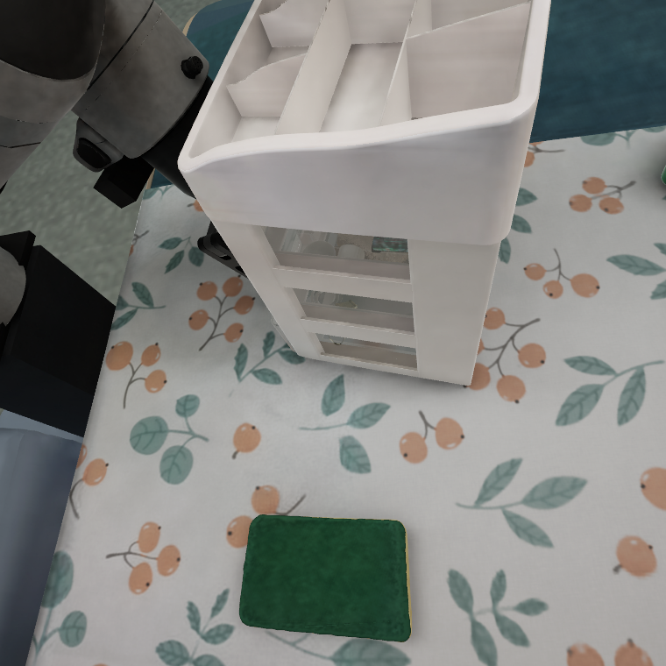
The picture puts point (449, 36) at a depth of 193 millimetres.
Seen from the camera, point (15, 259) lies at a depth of 513 millimetres.
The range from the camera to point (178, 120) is 310 millimetres.
